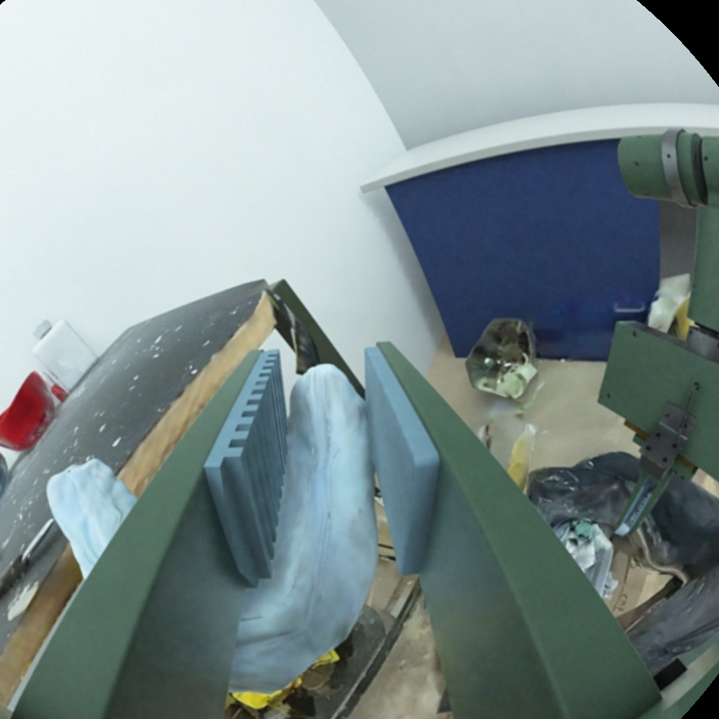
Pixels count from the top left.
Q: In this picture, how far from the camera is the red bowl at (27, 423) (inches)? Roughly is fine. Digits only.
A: 11
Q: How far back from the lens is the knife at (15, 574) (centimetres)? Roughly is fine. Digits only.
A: 9
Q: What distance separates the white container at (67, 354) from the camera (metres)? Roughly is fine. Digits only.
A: 0.40
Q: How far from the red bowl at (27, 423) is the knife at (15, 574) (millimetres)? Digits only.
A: 310
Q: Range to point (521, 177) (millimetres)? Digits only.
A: 820
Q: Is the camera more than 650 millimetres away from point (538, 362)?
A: Yes
